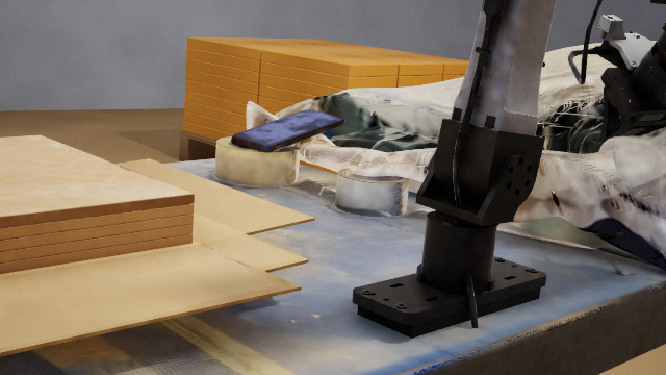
**Question:** How far is the beige rectangular slab at <40, 184> from where the picture was taken? In inches, please.
**Answer:** I'd estimate 32.4 inches.

**Question:** How far is the tape roll at <256, 171> from where the picture was taken? In inches, please.
**Answer:** I'd estimate 48.6 inches.

**Question:** How far is pixel <431, 89> from where the picture was taken? In inches, please.
**Answer:** I'd estimate 57.0 inches.

**Question:** How far is pixel <135, 218> from where the picture was taken? In inches, please.
**Answer:** I'd estimate 31.4 inches.

**Question:** How far is pixel <616, 144> from where the picture was taken? In inches, please.
**Answer:** I'd estimate 39.9 inches.

